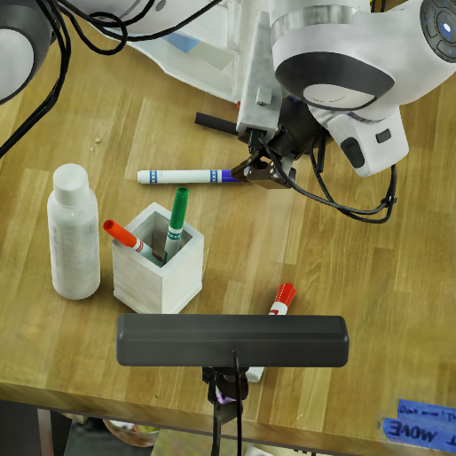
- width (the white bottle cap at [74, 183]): 3 centimeters
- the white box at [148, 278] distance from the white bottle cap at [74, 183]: 13 centimeters
